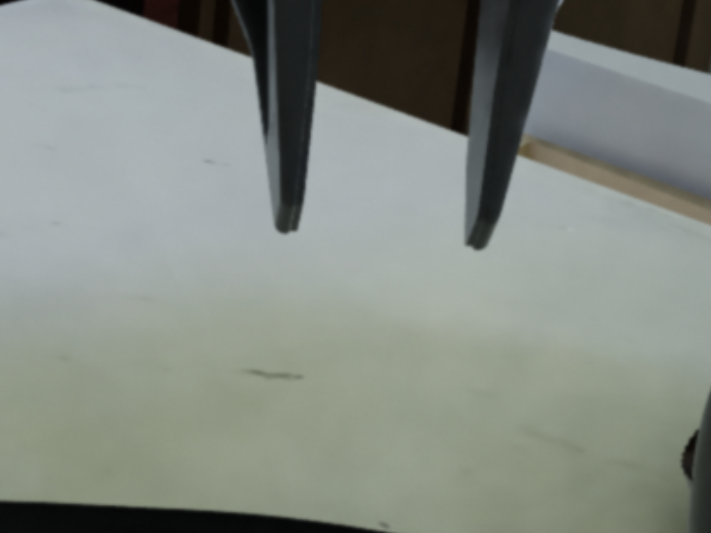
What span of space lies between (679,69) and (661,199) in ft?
0.147

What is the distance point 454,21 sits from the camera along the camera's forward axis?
1923mm

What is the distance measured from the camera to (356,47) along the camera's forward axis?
5.942ft

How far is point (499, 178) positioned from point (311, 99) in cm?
2.7

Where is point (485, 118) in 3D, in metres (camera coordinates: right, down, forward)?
(0.017, -0.020, 0.285)

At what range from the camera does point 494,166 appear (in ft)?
0.925

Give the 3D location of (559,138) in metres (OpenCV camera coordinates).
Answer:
(0.066, -0.041, 0.687)

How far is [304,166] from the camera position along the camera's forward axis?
0.921ft

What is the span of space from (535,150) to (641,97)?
42 millimetres

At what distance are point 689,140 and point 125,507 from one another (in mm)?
437

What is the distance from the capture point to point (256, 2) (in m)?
0.302

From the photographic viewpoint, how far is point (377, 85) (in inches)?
73.05

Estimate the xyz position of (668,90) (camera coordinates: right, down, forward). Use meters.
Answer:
(0.097, -0.055, 0.657)

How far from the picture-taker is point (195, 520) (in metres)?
0.246

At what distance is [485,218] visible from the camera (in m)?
0.285

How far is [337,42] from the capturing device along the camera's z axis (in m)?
1.786
